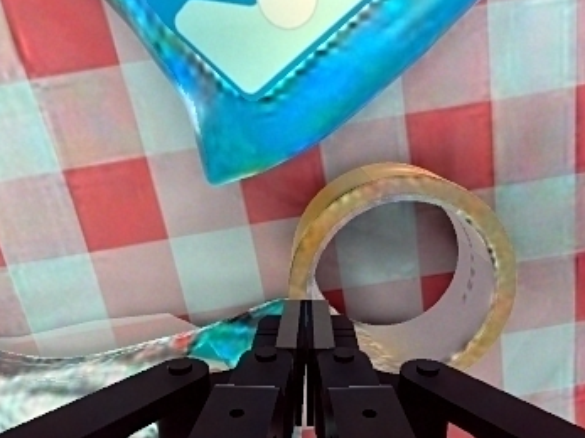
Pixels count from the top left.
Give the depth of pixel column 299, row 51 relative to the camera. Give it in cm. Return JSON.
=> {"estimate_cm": 18.8}
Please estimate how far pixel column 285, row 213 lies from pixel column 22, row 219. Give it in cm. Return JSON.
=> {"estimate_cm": 12.6}
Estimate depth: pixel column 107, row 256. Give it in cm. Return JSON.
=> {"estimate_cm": 25.4}
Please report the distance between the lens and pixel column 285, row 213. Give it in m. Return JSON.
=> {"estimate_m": 0.247}
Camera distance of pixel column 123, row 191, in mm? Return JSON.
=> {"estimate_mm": 248}
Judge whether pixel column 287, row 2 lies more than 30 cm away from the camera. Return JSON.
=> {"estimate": false}
